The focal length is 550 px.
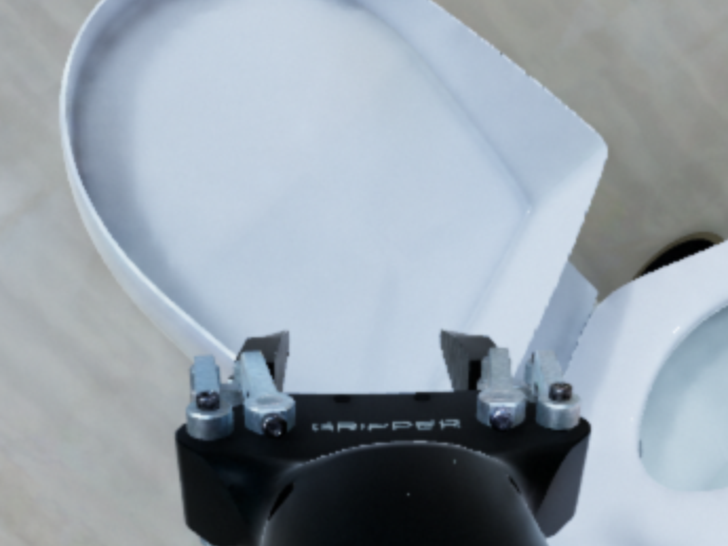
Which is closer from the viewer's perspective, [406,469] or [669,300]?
[406,469]

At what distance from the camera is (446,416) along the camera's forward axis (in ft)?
0.42

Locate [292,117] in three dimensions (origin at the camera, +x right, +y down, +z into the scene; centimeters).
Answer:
(-6.4, -14.0, 48.1)

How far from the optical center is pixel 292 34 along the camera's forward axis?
1.635ft

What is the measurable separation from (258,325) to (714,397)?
20.66 inches

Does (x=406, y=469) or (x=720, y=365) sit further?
(x=720, y=365)

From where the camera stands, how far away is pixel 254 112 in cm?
46.3

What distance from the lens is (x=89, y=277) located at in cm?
68.7

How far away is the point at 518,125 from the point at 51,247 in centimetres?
61.4

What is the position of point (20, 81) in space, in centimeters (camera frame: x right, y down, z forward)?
(-52.8, -28.1, 69.7)

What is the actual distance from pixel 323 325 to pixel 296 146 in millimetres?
159

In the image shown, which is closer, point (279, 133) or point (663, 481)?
point (279, 133)

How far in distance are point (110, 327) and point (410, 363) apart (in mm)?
414

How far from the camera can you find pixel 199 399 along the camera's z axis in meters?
0.11

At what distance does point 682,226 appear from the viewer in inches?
33.86

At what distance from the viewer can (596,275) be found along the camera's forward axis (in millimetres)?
1063

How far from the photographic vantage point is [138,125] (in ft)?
1.33
